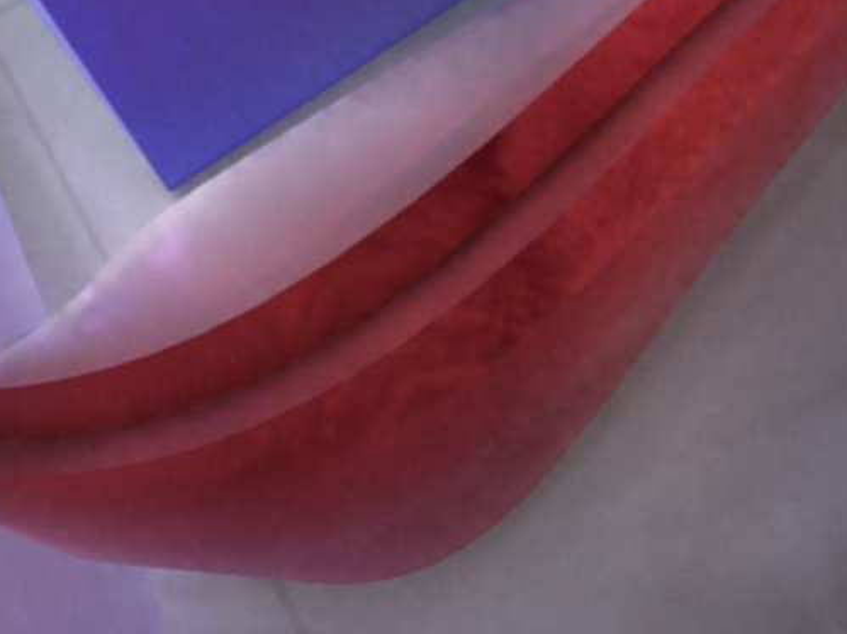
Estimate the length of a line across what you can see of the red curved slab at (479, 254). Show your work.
True size: about 17.4 cm
Opposite edges: (368, 82), (588, 422)
Size in pixels = sqrt((588 - 368)^2 + (422 - 82)^2) = 405 px
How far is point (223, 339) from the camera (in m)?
0.266
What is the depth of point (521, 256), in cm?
25.9
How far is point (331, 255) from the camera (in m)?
0.267
